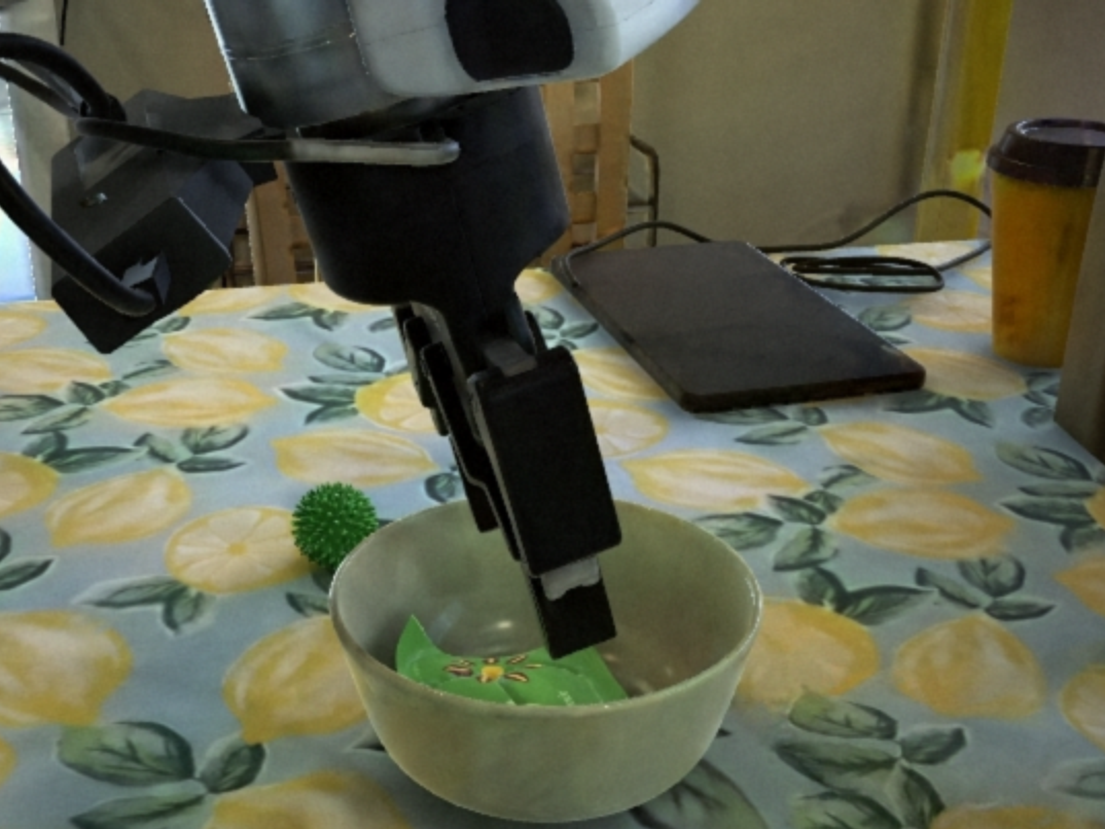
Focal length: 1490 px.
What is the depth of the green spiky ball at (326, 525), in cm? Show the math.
Real size ≈ 3.7 cm
Endpoints: (300, 551), (362, 492)
Size in the image = √((362 − 300)² + (551 − 492)²) = 86 px
Depth = focal length × real size / size in the image = 1490 × 3.7 / 86 = 64.1 cm
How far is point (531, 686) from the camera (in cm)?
50.9
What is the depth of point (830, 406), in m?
0.810
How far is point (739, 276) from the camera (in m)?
0.977
